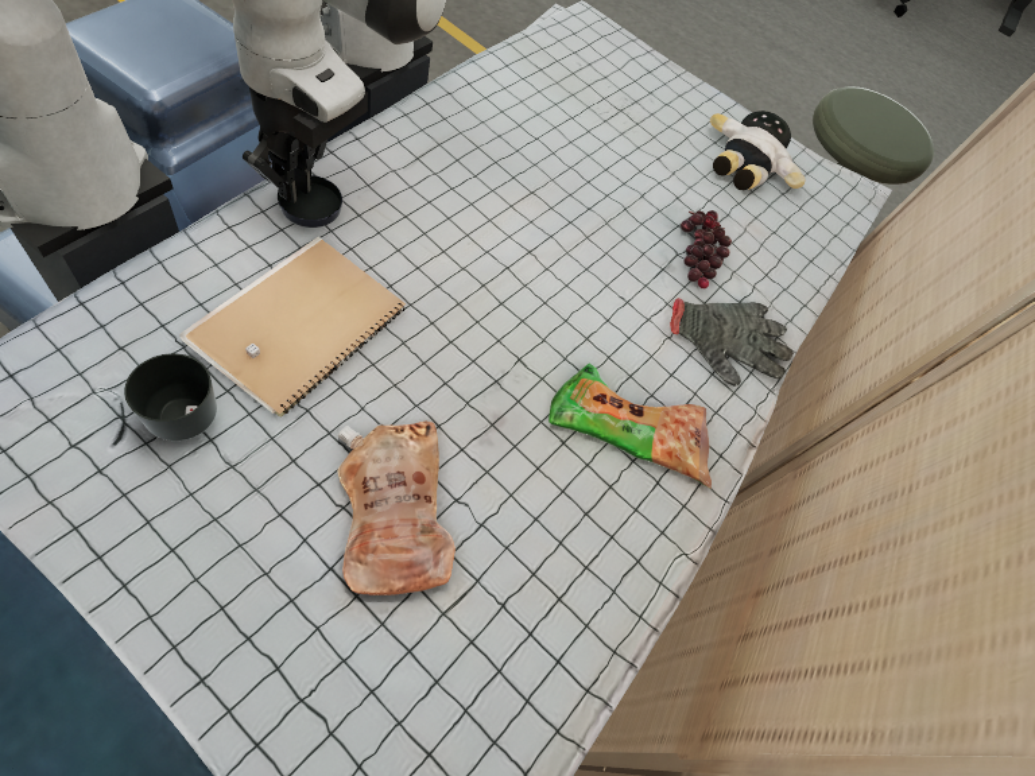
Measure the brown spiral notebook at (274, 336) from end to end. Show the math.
Actual size ≈ 21.0 cm
Edges: (229, 377), (356, 265)
Size in the image = √((356 − 229)² + (377 − 265)²) = 169 px
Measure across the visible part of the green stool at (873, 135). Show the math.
Actual size ≈ 29.5 cm
Edges: (815, 106), (930, 164)
Size in the image = √((930 − 815)² + (164 − 106)²) = 129 px
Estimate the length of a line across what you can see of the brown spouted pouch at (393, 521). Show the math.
Actual size ≈ 18.0 cm
Edges: (383, 425), (402, 594)
Size in the image = √((402 − 383)² + (594 − 425)²) = 170 px
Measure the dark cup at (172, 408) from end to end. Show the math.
Actual size ≈ 8.6 cm
Edges: (159, 355), (181, 440)
Size in the image = √((181 − 159)² + (440 − 355)²) = 88 px
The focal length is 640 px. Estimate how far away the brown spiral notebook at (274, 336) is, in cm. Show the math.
Depth = focal length × actual size ÷ size in the image = 640 × 21.0 ÷ 169 = 79.5 cm
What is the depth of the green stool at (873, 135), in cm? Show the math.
Depth = focal length × actual size ÷ size in the image = 640 × 29.5 ÷ 129 = 146.4 cm
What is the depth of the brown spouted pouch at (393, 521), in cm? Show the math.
Depth = focal length × actual size ÷ size in the image = 640 × 18.0 ÷ 170 = 67.8 cm
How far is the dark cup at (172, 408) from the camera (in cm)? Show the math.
Depth = focal length × actual size ÷ size in the image = 640 × 8.6 ÷ 88 = 62.5 cm
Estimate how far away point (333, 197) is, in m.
0.856
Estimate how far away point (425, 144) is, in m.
0.953
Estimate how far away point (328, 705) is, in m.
0.569
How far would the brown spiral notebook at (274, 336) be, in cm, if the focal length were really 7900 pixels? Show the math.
Depth = focal length × actual size ÷ size in the image = 7900 × 21.0 ÷ 169 = 981.7 cm
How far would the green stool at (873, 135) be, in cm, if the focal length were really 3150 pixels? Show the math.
Depth = focal length × actual size ÷ size in the image = 3150 × 29.5 ÷ 129 = 720.3 cm
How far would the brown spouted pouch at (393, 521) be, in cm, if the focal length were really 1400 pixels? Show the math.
Depth = focal length × actual size ÷ size in the image = 1400 × 18.0 ÷ 170 = 148.2 cm
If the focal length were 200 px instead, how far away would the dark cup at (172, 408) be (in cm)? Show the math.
Depth = focal length × actual size ÷ size in the image = 200 × 8.6 ÷ 88 = 19.5 cm
